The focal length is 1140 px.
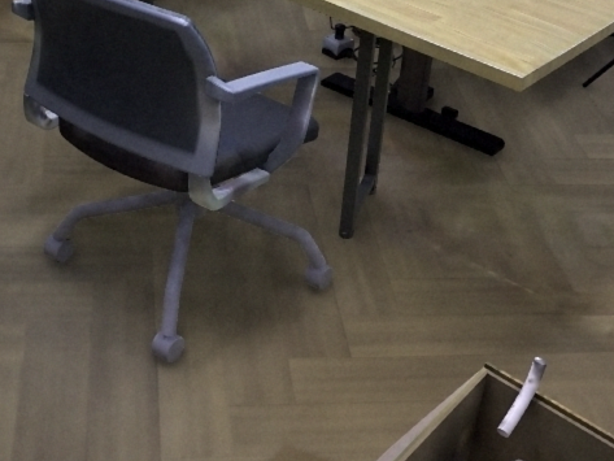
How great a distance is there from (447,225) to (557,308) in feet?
1.297

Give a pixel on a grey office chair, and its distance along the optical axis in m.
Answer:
[140,61], 2.098 m

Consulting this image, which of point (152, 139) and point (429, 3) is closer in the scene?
point (152, 139)

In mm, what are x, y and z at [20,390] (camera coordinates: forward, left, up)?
(2333, 588, -327)

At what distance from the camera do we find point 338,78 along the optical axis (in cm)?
354.9

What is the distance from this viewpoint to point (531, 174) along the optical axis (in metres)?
3.232

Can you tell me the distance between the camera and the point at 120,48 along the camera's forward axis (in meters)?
2.102

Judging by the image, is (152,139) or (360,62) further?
(360,62)

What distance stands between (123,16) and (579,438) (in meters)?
1.044

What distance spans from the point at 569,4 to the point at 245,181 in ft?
2.667

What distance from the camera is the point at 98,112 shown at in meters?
2.226

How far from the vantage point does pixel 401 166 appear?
10.515ft

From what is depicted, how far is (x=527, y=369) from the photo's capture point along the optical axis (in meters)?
2.532

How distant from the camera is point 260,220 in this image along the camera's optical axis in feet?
8.544

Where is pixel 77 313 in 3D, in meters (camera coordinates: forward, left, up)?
(2.551, 0.515, -0.186)

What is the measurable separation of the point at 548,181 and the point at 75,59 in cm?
151.8

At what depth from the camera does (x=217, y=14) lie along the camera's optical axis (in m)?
3.948

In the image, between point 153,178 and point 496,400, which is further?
point 153,178
